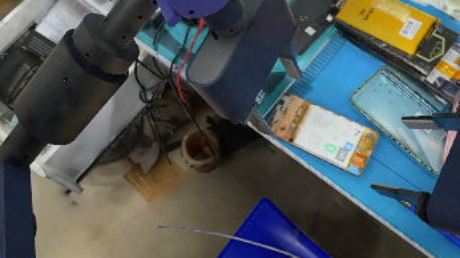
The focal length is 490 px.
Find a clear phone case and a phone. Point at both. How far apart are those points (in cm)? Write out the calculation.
Clear phone case: at (392, 105), depth ≈ 70.2 cm
Phone: at (331, 138), depth ≈ 68.9 cm
Difference in the image plane ≈ 10.1 cm
Depth difference = 70.2 - 68.9 = 1.3 cm
Total distance = √(difference in the image plane² + depth difference²) = √(10.1² + 1.3²) = 10.2 cm
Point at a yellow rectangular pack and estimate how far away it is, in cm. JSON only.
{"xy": [378, 5], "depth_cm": 74.3}
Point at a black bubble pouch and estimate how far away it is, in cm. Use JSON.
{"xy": [420, 67], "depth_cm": 69.3}
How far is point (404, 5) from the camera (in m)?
0.735
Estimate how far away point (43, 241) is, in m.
1.445
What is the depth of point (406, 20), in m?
0.724
